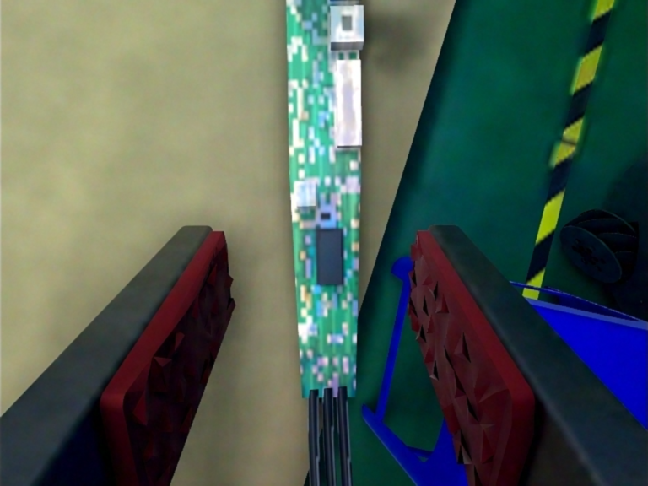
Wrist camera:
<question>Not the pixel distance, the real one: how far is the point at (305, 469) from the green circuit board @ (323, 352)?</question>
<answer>0.026 m</answer>
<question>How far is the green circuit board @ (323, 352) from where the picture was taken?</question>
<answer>0.088 m</answer>
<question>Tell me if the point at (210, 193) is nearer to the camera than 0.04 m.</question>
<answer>No</answer>
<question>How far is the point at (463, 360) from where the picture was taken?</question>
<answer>0.047 m</answer>
